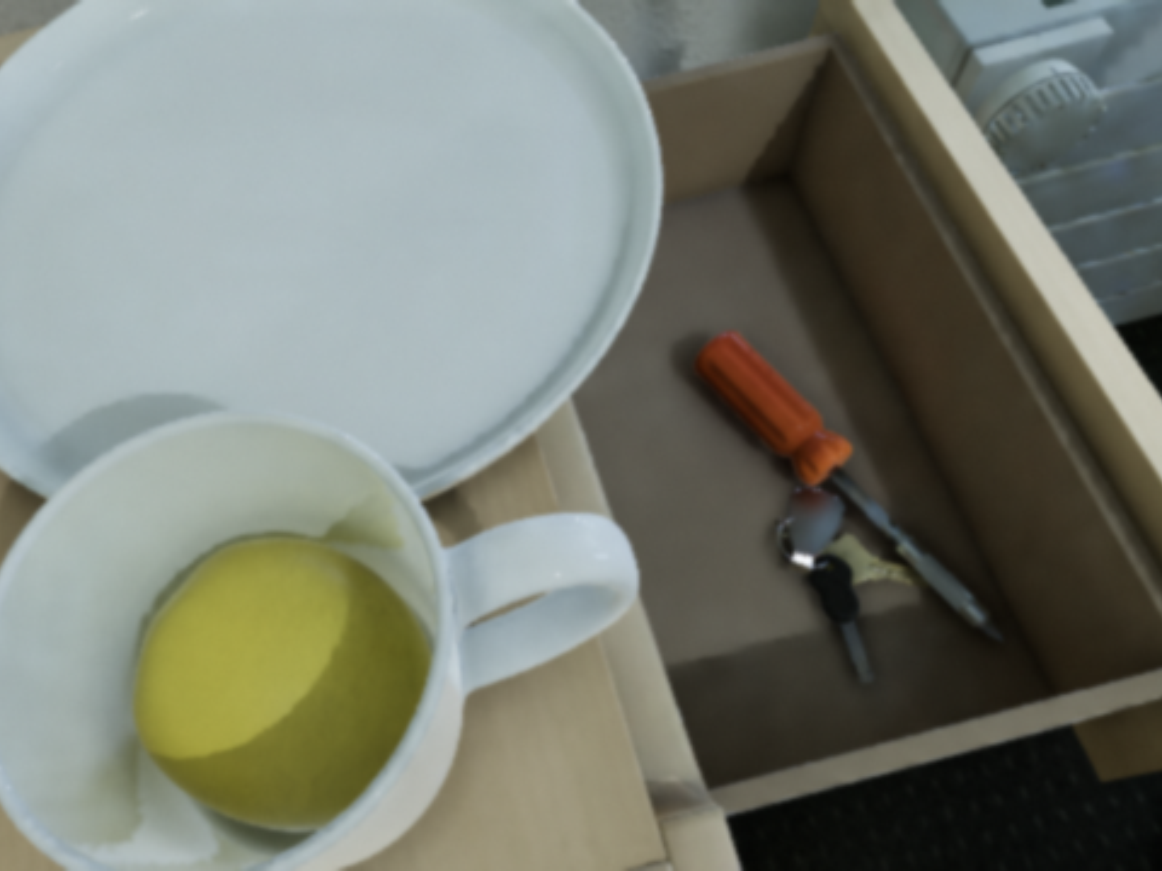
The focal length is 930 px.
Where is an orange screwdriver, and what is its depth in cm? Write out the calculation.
Position in the image: (744, 364)
Endpoints: (707, 343), (1002, 638)
Span in pixels = √((1002 - 707)² + (638 - 343)²) = 417 px
Actual span ≈ 18.8 cm
Depth = focal length × actual span / span in pixels = 930 × 18.8 / 417 = 41.9 cm
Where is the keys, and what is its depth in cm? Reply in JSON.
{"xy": [814, 514], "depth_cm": 45.2}
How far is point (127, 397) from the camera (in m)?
0.307
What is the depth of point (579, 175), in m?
0.331
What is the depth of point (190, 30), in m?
0.380
